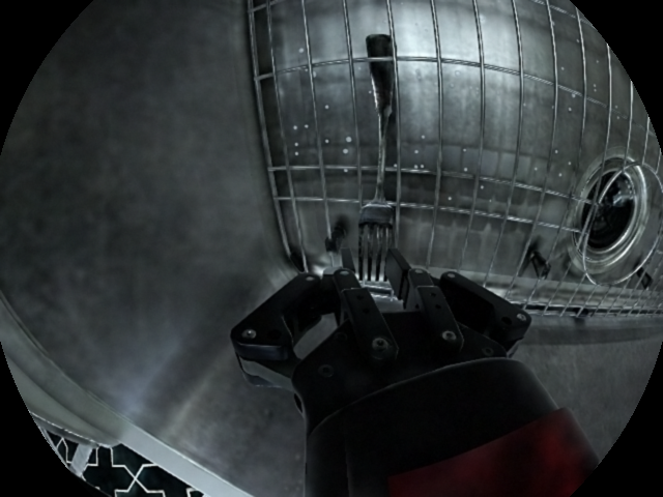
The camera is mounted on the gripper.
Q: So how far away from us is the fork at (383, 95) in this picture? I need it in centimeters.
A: Maybe 13.2 centimeters.
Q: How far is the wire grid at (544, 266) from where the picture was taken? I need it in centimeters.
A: I'd say 13.7 centimeters.
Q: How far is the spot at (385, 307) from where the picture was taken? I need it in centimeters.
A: 21.6 centimeters or so.
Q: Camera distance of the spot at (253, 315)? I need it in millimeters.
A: It's 90 millimeters away.
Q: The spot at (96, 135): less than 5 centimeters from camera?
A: No
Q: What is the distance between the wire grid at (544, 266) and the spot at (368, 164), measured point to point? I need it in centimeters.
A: Somewhere around 17.0 centimeters.
